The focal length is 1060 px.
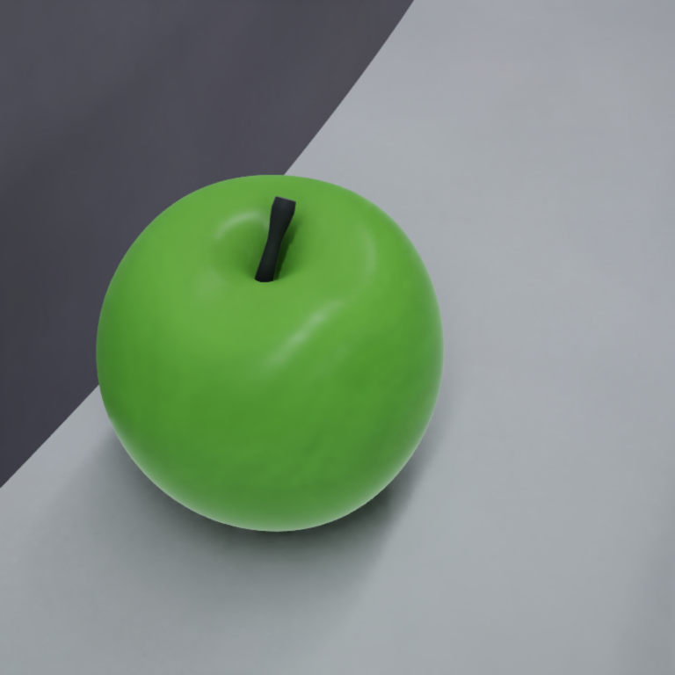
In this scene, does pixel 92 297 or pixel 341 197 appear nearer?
pixel 341 197

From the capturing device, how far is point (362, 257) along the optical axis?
224 mm

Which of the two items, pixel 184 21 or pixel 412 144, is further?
pixel 184 21

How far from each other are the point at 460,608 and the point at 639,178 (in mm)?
182

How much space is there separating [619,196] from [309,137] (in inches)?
35.92

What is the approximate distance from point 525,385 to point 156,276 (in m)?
0.119

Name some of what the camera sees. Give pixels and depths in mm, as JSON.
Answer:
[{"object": "green apple", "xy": [298, 352], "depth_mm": 207}]

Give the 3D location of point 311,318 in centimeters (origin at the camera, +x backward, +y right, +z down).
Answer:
(-21.0, -0.5, -0.4)

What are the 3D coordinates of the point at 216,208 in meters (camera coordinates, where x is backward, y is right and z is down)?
(-0.233, -0.027, -0.028)

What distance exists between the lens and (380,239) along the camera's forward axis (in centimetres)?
22.9

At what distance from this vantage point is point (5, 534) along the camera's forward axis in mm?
256

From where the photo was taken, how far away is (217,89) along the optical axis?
99.9cm

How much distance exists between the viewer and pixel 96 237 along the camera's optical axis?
2.914 ft

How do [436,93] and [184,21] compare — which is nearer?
[436,93]

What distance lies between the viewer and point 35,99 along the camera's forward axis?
759mm

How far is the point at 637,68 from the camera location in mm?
412

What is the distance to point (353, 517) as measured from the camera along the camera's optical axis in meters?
0.260

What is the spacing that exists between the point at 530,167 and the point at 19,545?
0.694 ft
